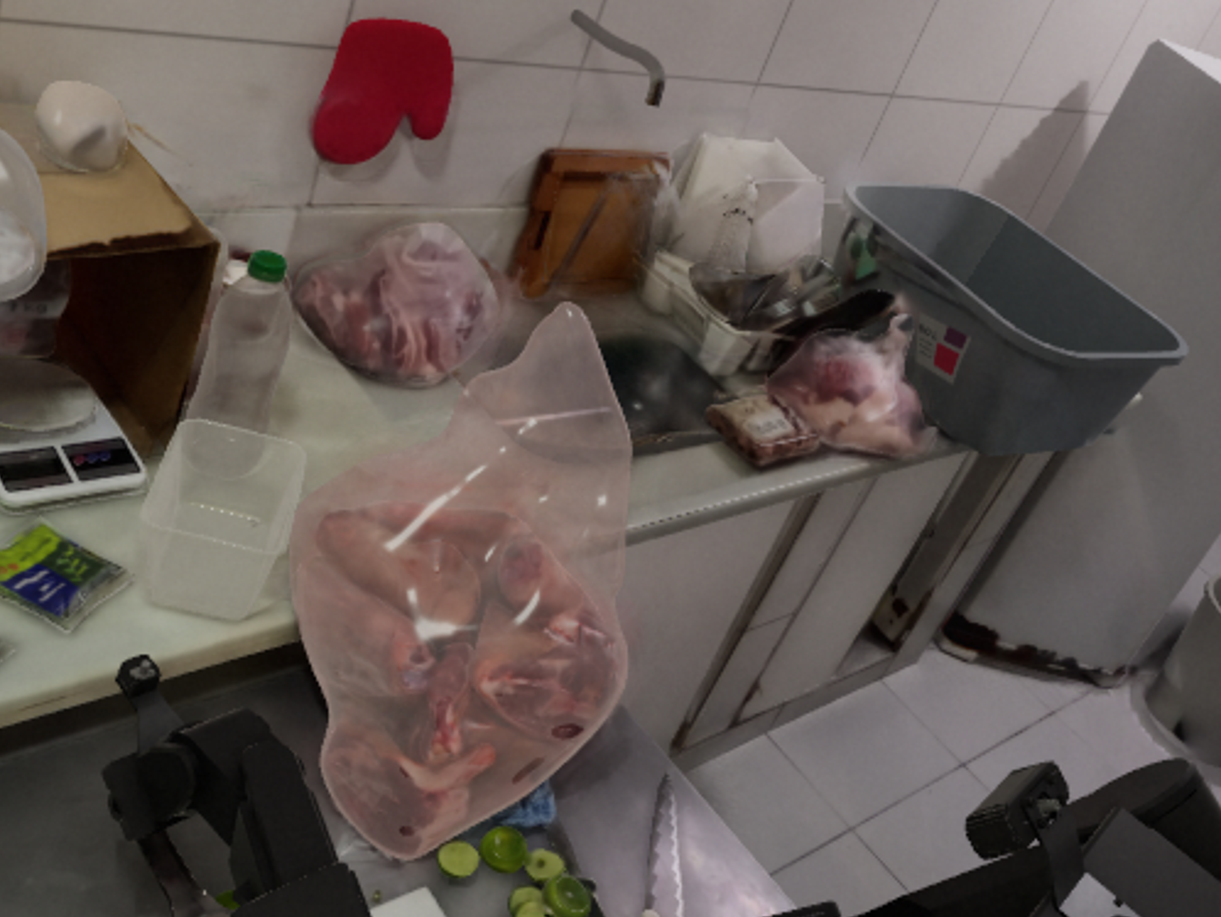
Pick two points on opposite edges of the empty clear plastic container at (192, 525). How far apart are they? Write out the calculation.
True size ≈ 14.3 cm
Edges: (145, 502), (289, 538)
Apparent size = √((289 − 145)² + (538 − 502)²) = 148 px
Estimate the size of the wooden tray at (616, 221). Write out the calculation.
True size ≈ 24.5 cm
Edges: (588, 296), (604, 154)
Apparent size = √((604 − 588)² + (296 − 154)²) = 143 px
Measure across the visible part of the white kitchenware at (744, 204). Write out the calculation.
True size ≈ 29.5 cm
Edges: (667, 199), (823, 211)
Apparent size = √((823 − 667)² + (211 − 199)²) = 156 px
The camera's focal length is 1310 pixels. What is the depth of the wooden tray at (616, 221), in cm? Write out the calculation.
Distance = focal length × true size / apparent size = 1310 × 24.5 / 143 = 224.4 cm
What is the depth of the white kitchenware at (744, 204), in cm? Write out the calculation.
Distance = focal length × true size / apparent size = 1310 × 29.5 / 156 = 247.7 cm
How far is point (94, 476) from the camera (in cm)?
140.3
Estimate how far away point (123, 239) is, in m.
1.322
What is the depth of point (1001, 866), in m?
1.121
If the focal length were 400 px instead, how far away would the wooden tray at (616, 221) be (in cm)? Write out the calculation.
Distance = focal length × true size / apparent size = 400 × 24.5 / 143 = 68.5 cm
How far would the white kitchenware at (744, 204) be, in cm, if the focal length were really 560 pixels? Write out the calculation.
Distance = focal length × true size / apparent size = 560 × 29.5 / 156 = 105.9 cm
